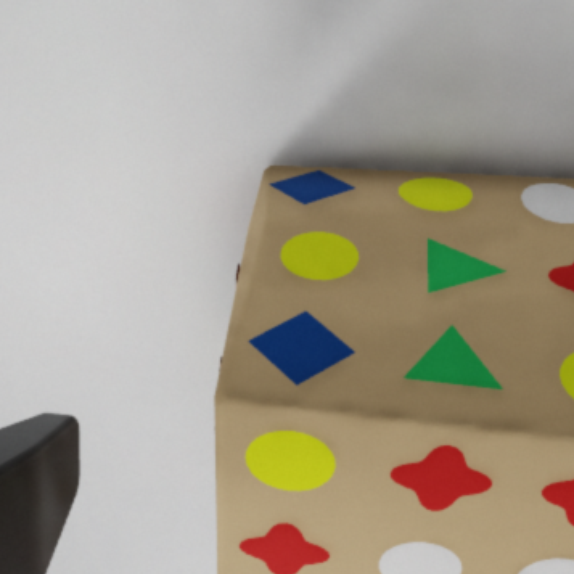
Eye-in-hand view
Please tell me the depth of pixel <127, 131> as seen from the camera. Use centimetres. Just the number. 14.6
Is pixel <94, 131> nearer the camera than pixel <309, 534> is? No.
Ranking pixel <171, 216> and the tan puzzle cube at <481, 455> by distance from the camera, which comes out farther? pixel <171, 216>
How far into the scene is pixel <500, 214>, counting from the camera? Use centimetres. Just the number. 13.1
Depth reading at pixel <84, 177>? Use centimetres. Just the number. 15.3
